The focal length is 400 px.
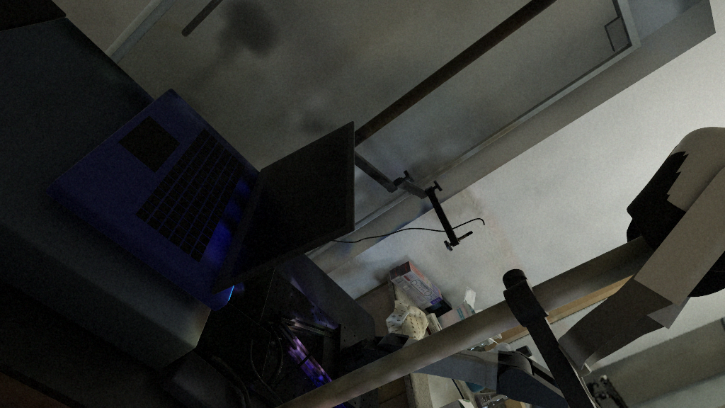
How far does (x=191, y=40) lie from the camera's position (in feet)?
3.740

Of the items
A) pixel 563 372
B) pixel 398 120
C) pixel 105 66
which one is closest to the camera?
pixel 563 372

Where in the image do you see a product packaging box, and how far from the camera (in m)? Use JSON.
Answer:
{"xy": [408, 283], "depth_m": 1.453}

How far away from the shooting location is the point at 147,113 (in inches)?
26.74

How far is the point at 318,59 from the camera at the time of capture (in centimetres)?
119.6

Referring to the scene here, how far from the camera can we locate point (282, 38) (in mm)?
1154

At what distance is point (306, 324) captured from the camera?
914 mm

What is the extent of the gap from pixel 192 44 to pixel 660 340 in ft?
5.783

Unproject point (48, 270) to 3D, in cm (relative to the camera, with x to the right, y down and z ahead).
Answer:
(-38.7, 8.3, 48.9)

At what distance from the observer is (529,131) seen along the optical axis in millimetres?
1302

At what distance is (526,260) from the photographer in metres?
1.544

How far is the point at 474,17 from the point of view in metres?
1.159

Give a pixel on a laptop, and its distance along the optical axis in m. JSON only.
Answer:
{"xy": [211, 200], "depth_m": 0.694}

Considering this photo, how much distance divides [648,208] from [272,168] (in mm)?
680

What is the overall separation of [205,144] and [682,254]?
73.7 cm

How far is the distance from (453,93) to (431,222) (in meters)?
0.441

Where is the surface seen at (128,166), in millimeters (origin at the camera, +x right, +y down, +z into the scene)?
(-343, -54, 581)

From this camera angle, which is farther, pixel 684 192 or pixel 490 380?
pixel 490 380
